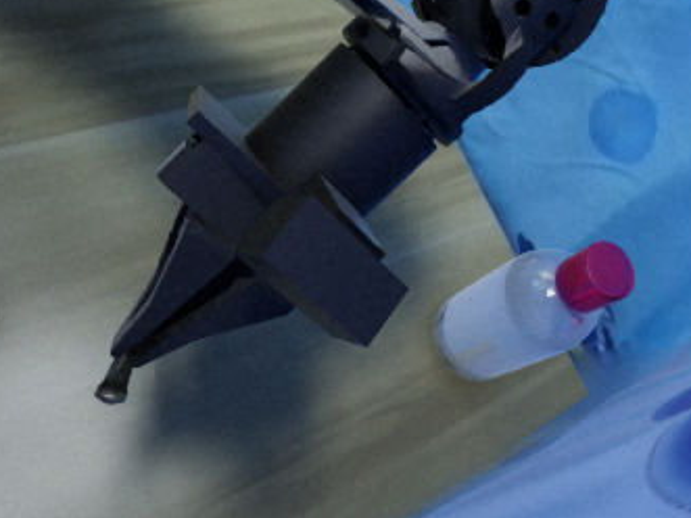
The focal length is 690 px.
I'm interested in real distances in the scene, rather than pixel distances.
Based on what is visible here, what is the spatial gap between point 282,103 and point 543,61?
0.333 feet

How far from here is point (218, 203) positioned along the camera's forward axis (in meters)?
0.25

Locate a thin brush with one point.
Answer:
(113, 395)

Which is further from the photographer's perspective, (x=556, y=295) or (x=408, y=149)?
(x=556, y=295)

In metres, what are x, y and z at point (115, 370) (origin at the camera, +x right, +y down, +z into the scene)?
(-0.090, 0.045, 0.283)

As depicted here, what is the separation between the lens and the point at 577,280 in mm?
418

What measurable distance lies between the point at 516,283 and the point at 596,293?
0.06m

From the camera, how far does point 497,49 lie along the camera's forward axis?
0.25m

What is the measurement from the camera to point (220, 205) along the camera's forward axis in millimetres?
254

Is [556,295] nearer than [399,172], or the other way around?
[399,172]

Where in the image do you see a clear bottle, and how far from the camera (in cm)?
(477, 326), 49.4 cm

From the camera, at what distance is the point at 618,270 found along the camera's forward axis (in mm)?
418

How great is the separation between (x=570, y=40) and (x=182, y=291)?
17.6 centimetres

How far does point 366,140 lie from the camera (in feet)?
0.84

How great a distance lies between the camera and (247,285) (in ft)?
0.88

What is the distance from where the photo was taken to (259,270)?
203 mm

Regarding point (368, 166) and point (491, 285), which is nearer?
point (368, 166)

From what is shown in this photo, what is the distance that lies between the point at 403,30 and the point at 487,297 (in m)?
0.26

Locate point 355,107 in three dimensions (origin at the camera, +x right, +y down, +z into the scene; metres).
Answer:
(0.004, -0.055, 0.255)
